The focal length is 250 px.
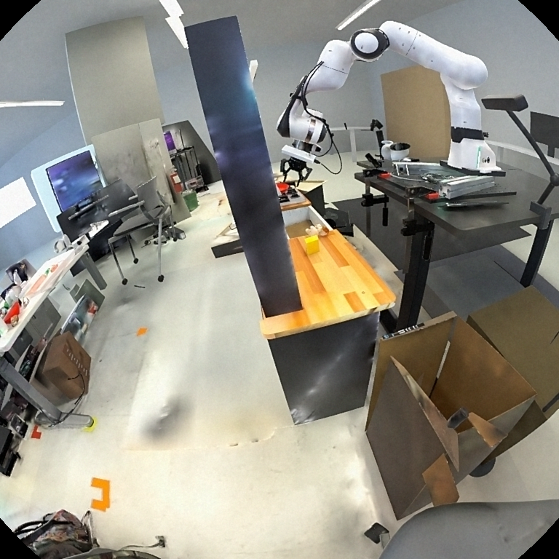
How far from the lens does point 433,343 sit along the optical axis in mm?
641

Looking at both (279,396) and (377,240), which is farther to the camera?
(377,240)

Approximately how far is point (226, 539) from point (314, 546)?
281 mm

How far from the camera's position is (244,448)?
31.24 inches

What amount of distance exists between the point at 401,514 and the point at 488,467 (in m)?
0.363

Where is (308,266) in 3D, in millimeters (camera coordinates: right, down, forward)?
(77, -35, 659)

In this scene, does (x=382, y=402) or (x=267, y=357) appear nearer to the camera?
(x=382, y=402)

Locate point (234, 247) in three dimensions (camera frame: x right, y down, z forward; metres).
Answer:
(-0.388, -0.281, 2.160)

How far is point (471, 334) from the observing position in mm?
550

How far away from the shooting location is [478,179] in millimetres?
564

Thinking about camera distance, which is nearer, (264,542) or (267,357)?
(264,542)

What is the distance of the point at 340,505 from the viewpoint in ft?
1.846

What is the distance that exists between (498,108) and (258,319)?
53.21 inches

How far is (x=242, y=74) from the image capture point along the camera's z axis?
27.7 centimetres

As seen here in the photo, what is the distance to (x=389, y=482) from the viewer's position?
561 millimetres

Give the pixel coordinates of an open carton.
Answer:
(475, 389)

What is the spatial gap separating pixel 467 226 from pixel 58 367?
1.737 metres

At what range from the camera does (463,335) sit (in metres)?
0.580
